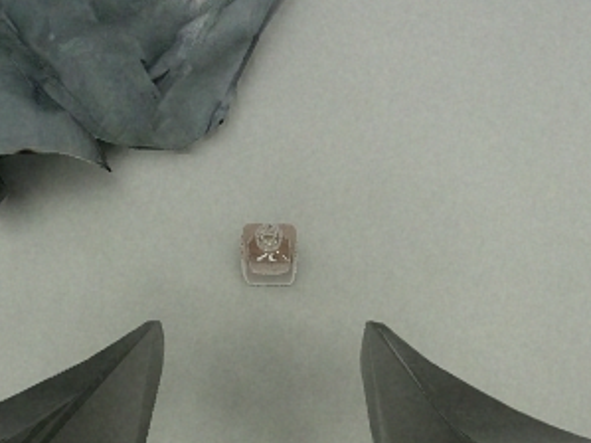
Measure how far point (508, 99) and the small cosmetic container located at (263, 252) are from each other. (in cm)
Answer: About 19.2cm
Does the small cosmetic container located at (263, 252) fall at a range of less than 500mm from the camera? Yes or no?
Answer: Yes
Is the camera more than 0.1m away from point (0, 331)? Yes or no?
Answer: Yes
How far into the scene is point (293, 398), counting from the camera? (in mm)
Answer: About 225mm
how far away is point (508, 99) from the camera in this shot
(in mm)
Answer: About 301mm
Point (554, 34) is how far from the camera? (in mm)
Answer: About 323mm
